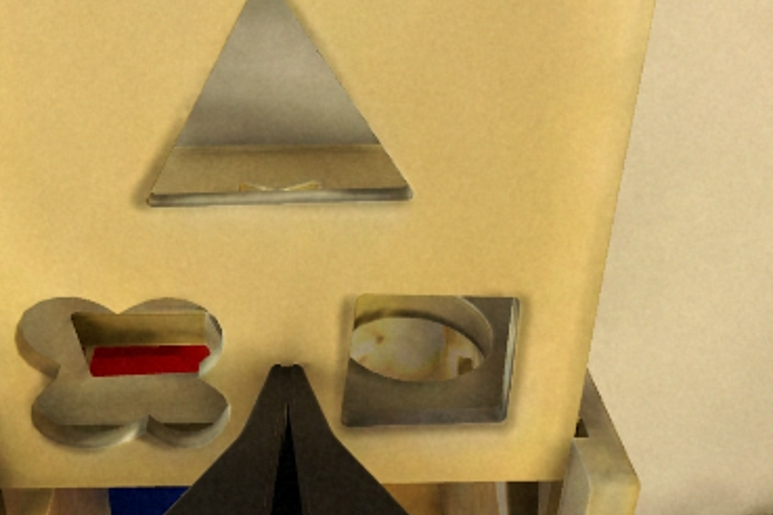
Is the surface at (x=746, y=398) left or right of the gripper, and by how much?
right 0.18 m
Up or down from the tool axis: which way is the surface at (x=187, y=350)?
down
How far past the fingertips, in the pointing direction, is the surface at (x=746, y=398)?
0.17 m
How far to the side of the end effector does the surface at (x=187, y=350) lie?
left 0.03 m
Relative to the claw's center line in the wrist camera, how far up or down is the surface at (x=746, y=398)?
down 0.08 m
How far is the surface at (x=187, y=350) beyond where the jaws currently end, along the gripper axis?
0.08 m
